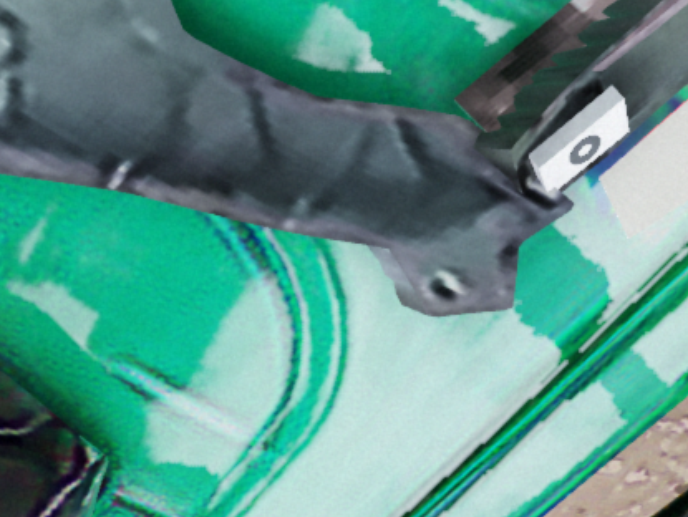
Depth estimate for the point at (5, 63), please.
14.1 cm
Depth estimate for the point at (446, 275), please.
15.1 cm
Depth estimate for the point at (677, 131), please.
15.4 cm
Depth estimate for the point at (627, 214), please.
16.2 cm
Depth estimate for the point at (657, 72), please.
14.4 cm
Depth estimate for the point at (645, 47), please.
13.9 cm
